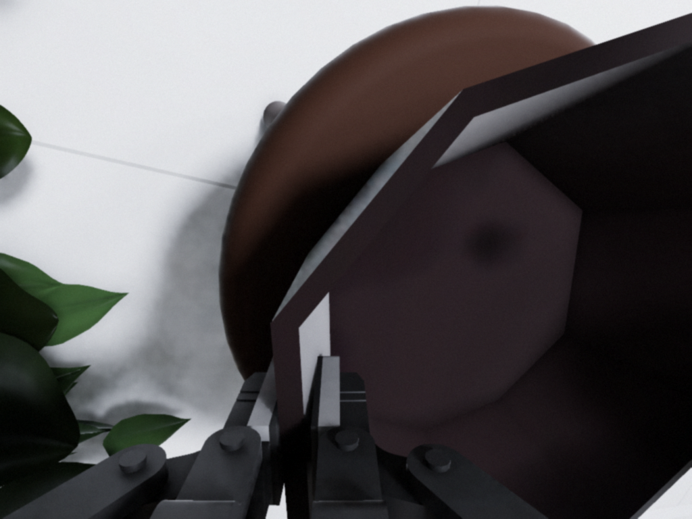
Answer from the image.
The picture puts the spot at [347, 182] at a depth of 160 millimeters.
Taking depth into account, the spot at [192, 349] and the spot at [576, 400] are 284 millimeters apart.
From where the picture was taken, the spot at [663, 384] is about 201 millimeters away.
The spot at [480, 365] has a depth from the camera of 214 millimeters.
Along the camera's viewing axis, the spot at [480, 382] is 219 millimeters out.
